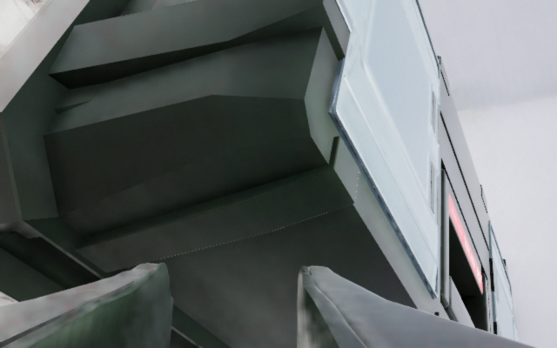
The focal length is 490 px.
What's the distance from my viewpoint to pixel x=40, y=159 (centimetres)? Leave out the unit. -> 14.1
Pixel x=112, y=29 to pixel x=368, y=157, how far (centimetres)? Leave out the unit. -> 8.8
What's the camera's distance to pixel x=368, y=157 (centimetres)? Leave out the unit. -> 14.3
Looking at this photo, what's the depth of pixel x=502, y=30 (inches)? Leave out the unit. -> 21.4
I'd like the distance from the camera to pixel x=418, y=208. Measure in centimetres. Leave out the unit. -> 18.4
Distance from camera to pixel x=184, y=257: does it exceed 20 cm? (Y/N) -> N
